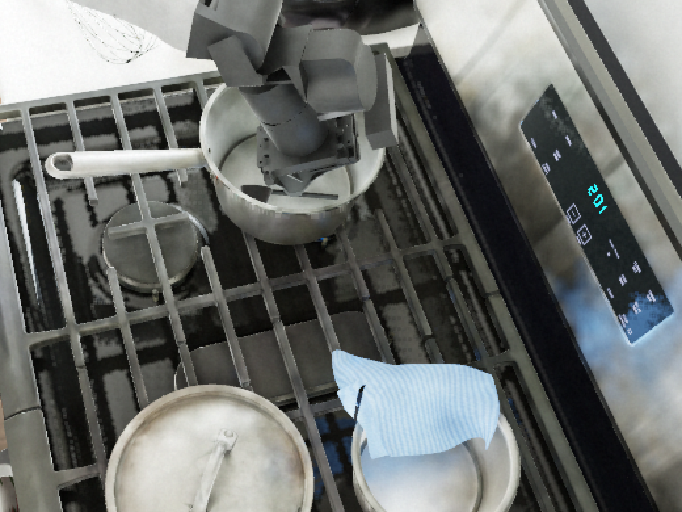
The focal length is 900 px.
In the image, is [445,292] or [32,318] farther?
[445,292]

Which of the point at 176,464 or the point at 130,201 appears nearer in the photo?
the point at 176,464

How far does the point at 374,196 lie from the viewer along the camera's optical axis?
1113 mm

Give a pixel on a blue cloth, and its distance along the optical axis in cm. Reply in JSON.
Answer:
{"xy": [416, 410], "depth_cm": 82.7}

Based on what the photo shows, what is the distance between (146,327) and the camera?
0.979m

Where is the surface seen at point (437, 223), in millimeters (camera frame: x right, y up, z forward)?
(115, 38, 1076)

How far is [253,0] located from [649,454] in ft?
1.739

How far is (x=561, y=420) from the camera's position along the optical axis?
0.969 metres

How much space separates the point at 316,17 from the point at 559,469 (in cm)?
63.1

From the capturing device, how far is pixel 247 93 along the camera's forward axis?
79.5 cm

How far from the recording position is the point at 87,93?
104.1 cm

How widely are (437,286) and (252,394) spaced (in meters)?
0.289

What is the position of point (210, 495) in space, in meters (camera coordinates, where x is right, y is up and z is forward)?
(-0.121, -0.221, 0.821)

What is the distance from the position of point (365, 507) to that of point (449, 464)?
0.104 metres

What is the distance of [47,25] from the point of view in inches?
44.29

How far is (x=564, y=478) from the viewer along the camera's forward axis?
0.905 metres

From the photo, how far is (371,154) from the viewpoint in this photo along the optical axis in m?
0.970

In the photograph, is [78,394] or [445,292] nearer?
[78,394]
